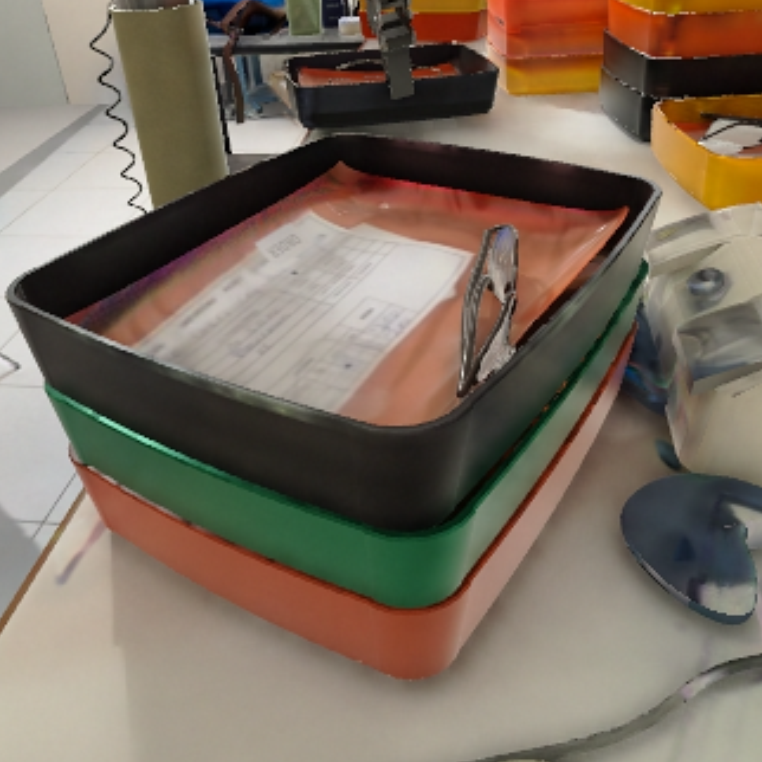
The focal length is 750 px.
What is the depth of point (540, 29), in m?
0.87
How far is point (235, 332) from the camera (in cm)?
30.8
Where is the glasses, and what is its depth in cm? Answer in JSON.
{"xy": [505, 249], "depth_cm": 31.0}
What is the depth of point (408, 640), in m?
0.23
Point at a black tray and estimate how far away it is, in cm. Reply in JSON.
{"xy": [474, 88], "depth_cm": 79.0}
